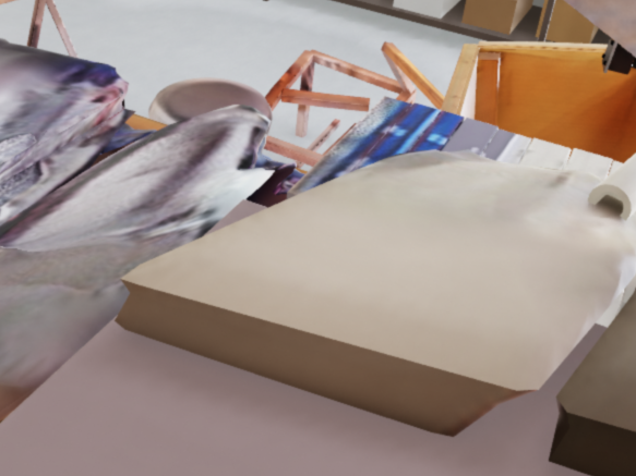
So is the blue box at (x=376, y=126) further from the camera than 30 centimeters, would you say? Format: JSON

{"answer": true}

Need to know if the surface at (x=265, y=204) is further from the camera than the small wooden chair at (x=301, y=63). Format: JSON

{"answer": false}

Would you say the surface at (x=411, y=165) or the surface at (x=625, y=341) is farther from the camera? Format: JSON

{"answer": "surface at (x=411, y=165)"}

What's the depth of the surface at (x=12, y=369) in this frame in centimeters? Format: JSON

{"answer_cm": 32.8}

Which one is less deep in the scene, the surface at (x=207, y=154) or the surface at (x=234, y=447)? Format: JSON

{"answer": "surface at (x=234, y=447)"}

